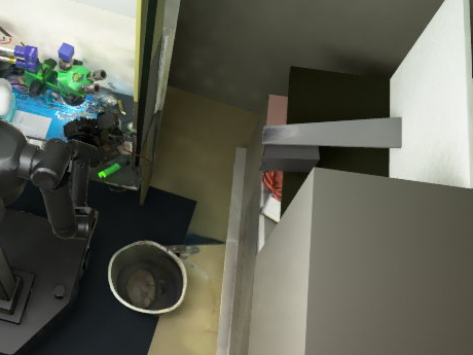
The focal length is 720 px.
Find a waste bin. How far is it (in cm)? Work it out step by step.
Position in the image: (166, 267)
Endpoints: (108, 278), (186, 278)
Span in the image = 186 − 108 = 78 px
Actual span ≈ 34.0 cm
Distance = focal length × actual span ÷ span in the image = 720 × 34.0 ÷ 78 = 313.8 cm
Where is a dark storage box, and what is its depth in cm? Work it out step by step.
Position in the image: (300, 154)
Endpoints: (261, 157), (319, 159)
Span in the image = √((319 − 261)² + (159 − 157)²) = 58 px
Actual span ≈ 19.8 cm
Distance = focal length × actual span ÷ span in the image = 720 × 19.8 ÷ 58 = 245.8 cm
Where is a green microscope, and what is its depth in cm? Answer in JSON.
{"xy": [22, 54], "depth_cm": 250.2}
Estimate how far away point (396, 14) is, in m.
2.723
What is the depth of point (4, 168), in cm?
204.6
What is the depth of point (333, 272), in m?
1.829
